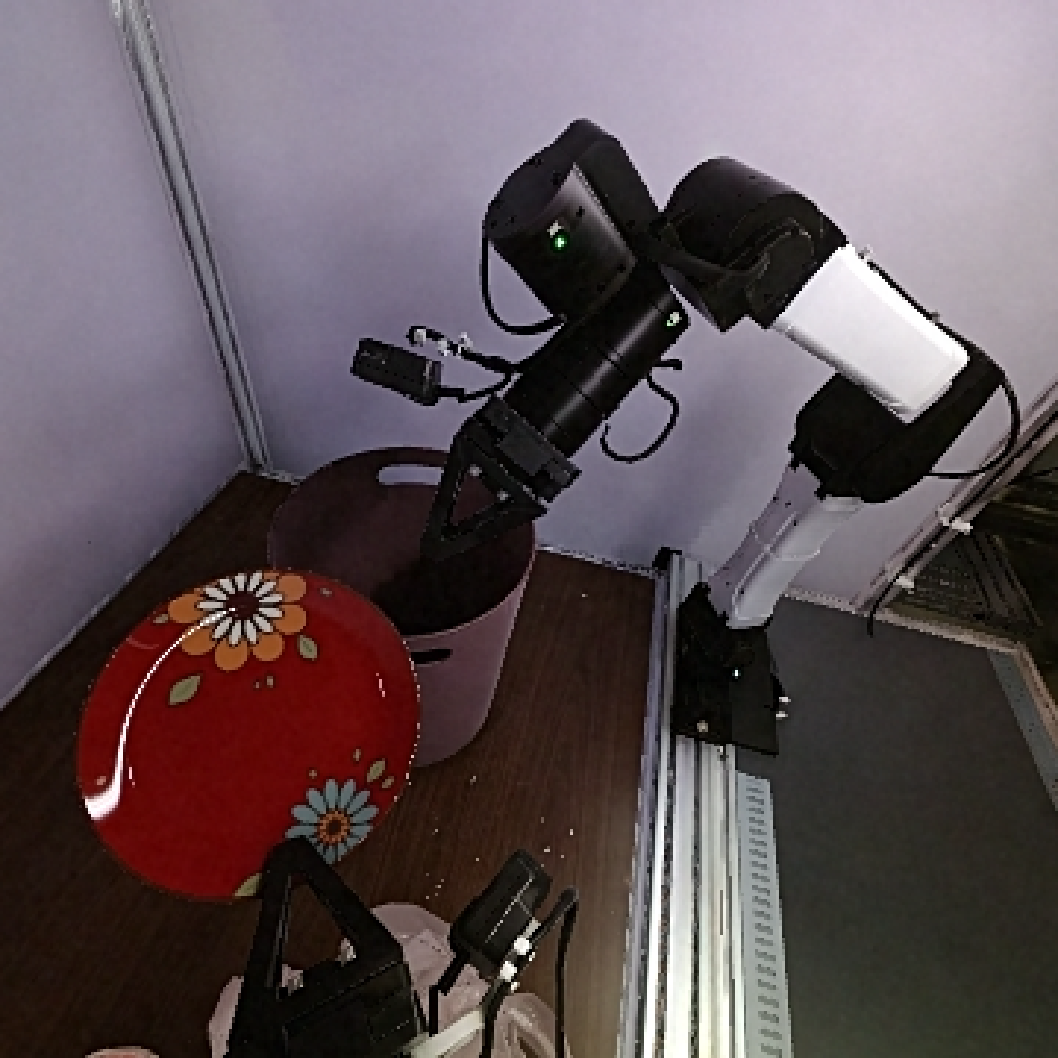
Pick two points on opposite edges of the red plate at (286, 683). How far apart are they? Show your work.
Real size: about 13.7 cm
Edges: (185, 591), (290, 837)
Size in the image = sqrt((290 - 185)^2 + (837 - 591)^2) = 267 px
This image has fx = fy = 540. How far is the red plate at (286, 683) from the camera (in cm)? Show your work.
Distance = focal length * real size / size in the image = 540 * 13.7 / 267 = 27.7 cm
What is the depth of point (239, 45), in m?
0.563
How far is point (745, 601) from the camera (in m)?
0.569
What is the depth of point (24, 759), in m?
0.567
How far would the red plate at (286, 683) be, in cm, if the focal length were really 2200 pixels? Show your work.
Distance = focal length * real size / size in the image = 2200 * 13.7 / 267 = 112.9 cm
